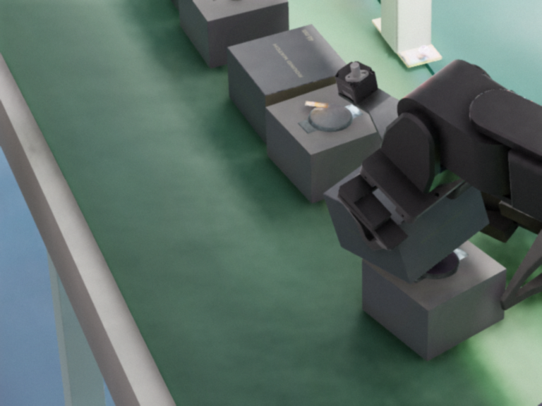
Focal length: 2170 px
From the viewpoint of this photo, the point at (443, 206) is 6.0 ft away.
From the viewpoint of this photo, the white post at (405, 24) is 7.3 ft away.
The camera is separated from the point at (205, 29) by 7.3 ft.
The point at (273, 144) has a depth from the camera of 6.9 ft.
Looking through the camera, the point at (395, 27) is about 7.3 ft away.
